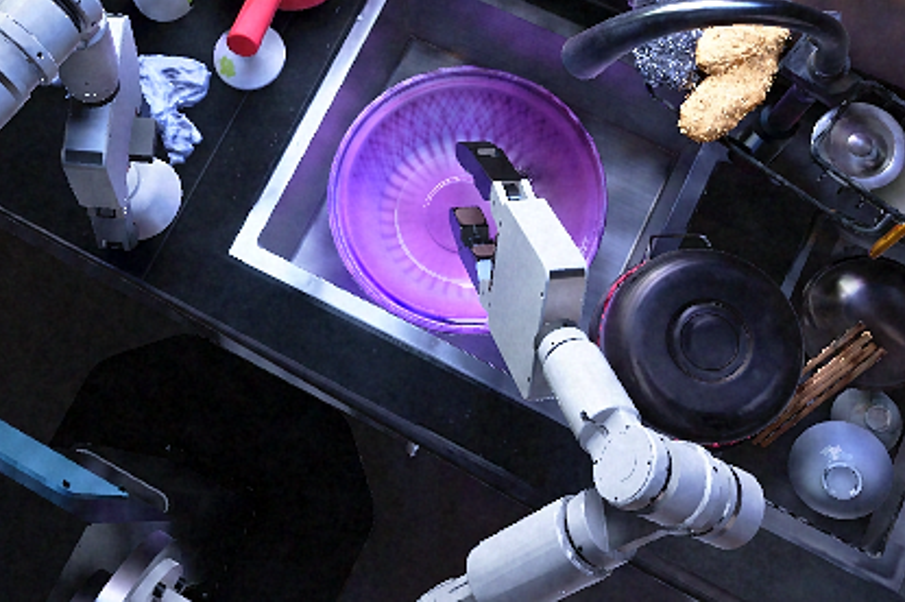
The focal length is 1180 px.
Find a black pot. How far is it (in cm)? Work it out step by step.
Location: (685, 339)
Edge pixels: (618, 277), (780, 413)
Size in the image = √((780 − 618)² + (413 − 277)²) = 212 px
Real size ≈ 22.8 cm
Distance from the camera = focal length × real size / size in the image = 1180 × 22.8 / 212 = 126.9 cm
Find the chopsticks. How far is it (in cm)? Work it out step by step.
Location: (847, 356)
Edge pixels: (752, 443), (874, 344)
Size in the image = √((874 − 752)² + (443 − 344)²) = 157 px
Real size ≈ 17.8 cm
Distance from the camera = focal length × real size / size in the image = 1180 × 17.8 / 157 = 133.8 cm
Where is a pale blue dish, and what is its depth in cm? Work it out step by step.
Location: (847, 452)
Edge pixels: (806, 503), (874, 436)
Size in the image = √((874 − 806)² + (503 − 436)²) = 95 px
Real size ≈ 10.5 cm
Distance from the camera = focal length × real size / size in the image = 1180 × 10.5 / 95 = 130.4 cm
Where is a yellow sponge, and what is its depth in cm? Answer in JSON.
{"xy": [722, 53], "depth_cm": 112.3}
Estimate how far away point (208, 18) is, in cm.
151.3
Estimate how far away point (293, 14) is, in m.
1.502
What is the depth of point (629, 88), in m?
1.492
